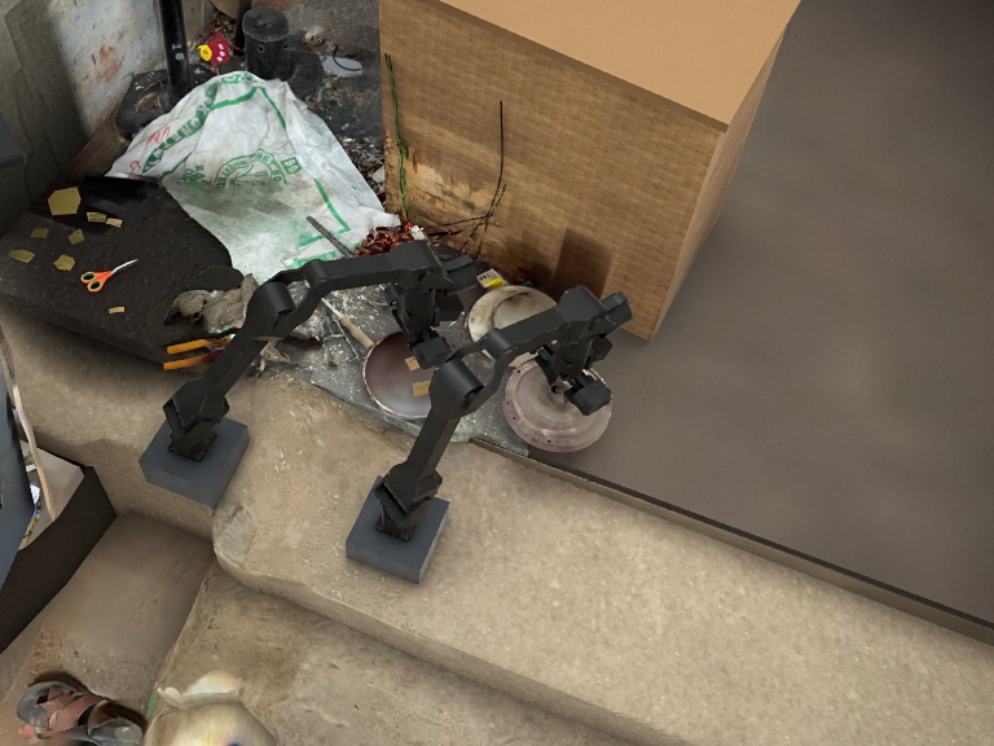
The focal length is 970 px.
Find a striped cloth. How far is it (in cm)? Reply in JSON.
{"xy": [209, 316], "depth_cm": 185.6}
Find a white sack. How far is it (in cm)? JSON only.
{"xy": [271, 156], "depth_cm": 209.1}
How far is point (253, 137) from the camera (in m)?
2.110
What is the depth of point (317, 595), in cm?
173.2
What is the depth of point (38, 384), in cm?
187.4
